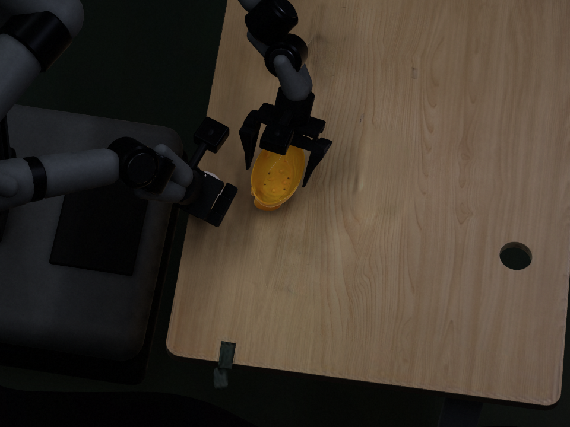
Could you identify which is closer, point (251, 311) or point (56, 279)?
point (251, 311)

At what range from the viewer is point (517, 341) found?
11.220 feet

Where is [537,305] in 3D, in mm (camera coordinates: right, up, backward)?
(387, -141, -3454)

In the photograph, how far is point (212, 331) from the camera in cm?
340.8

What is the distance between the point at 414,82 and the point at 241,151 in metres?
0.31

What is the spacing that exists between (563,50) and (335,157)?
43.6 centimetres

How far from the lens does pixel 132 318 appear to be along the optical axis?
3920 millimetres

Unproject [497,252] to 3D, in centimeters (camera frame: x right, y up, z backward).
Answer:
(33.0, -6.0, -349.9)

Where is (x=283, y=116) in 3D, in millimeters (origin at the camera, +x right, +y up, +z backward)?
(-2, 147, -3406)

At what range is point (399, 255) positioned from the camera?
11.446 feet

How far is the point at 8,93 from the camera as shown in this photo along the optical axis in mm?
3115

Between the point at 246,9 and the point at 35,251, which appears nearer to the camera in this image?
the point at 246,9

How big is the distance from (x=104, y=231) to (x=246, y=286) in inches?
23.94

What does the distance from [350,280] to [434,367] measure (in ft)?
0.63

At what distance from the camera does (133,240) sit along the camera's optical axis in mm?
3987

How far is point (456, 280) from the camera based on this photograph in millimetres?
3471

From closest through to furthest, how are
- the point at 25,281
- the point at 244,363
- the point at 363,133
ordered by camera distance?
the point at 244,363 → the point at 363,133 → the point at 25,281

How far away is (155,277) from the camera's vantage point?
399.7 centimetres

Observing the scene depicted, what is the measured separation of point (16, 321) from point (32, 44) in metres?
0.90

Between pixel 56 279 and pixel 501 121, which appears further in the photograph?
pixel 56 279

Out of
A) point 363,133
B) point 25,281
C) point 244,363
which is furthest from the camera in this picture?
point 25,281

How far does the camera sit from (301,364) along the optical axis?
3.38m

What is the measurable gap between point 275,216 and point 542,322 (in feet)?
1.46
